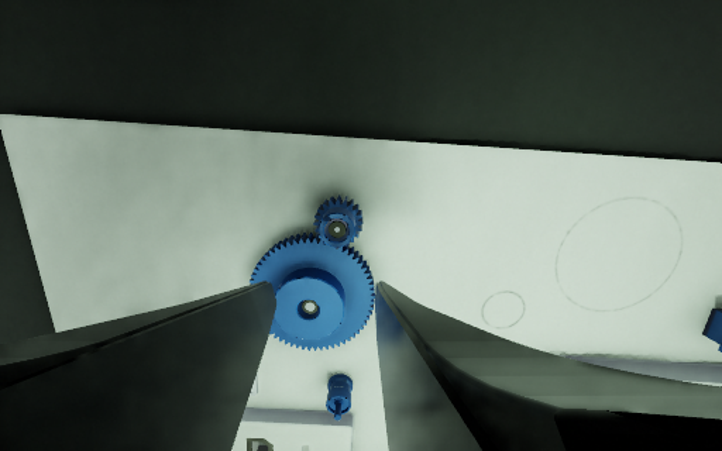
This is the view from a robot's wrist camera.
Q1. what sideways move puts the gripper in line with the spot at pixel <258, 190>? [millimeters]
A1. left by 36 millimeters

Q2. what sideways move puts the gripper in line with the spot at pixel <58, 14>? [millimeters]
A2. left by 116 millimeters

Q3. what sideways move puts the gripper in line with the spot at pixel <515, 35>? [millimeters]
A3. right by 79 millimeters

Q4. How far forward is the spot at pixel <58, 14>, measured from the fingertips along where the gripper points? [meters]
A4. about 0.090 meters

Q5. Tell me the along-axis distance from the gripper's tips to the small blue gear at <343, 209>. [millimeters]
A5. about 43 millimeters

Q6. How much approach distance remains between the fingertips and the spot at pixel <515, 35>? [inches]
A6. about 3.4 inches

